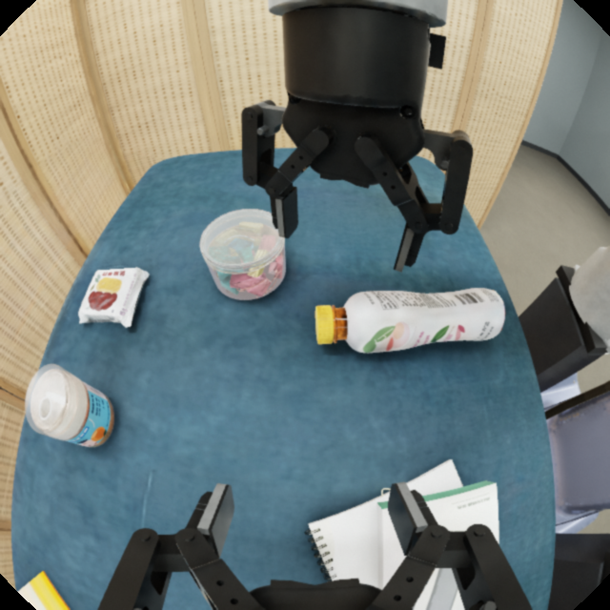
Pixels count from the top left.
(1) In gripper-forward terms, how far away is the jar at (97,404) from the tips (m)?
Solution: 0.092 m or so.
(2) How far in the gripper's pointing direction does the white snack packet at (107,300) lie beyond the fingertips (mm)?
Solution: I'd say 187 mm.
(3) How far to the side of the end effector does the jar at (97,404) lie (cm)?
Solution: 21.8 cm left, approximately.
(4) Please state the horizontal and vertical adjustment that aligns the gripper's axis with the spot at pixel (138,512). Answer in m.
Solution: It's 0.173 m left and 0.111 m down in the gripper's frame.
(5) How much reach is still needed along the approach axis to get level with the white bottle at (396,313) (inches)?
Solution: About 5.3 in, forward only.
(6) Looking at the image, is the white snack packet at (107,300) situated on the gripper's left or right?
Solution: Pretty sure it's left.
